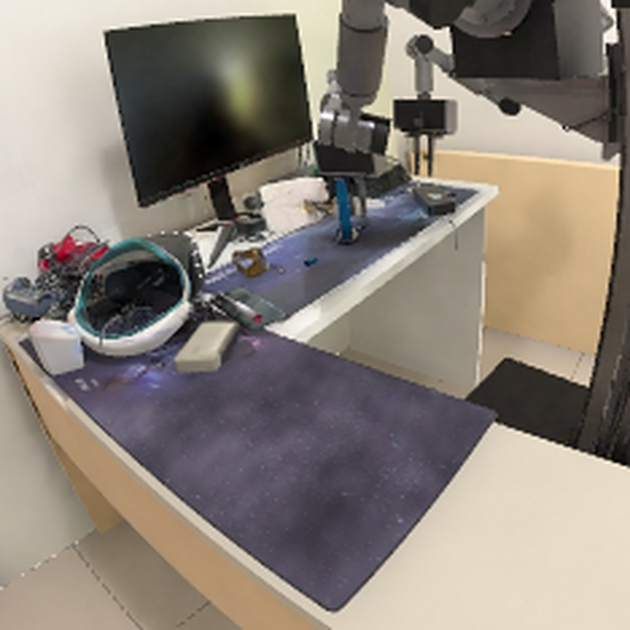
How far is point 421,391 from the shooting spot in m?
0.635

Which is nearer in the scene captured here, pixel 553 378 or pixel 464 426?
pixel 464 426

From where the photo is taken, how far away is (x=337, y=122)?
0.739 metres

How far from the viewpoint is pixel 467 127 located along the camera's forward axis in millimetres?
1802

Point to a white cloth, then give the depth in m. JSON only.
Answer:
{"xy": [284, 203], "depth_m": 1.287}

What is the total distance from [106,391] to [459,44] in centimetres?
76.2

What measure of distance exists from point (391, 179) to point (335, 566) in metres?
1.221

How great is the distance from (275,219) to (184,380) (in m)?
0.638

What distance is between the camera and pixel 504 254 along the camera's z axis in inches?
74.55

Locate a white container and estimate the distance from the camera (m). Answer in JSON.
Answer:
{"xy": [55, 356], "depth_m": 0.726}

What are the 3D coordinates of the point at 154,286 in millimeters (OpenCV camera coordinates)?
(-324, -55, 973)

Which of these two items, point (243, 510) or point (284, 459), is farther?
point (284, 459)

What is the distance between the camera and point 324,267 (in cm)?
100.6

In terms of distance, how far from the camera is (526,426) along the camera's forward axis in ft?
3.644

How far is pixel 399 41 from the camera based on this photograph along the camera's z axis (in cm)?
178.6

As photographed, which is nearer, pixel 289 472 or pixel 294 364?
pixel 289 472

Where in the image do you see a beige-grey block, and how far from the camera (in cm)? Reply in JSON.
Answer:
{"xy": [222, 337], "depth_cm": 76.3}

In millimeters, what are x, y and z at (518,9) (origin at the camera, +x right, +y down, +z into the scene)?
(289, -397, 546)

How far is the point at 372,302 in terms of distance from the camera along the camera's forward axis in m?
1.894

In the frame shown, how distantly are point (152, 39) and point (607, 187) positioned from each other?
1498 mm

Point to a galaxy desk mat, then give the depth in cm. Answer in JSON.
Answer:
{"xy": [394, 227], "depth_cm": 116.2}

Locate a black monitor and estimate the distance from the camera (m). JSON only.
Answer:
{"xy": [240, 109], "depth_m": 1.130}
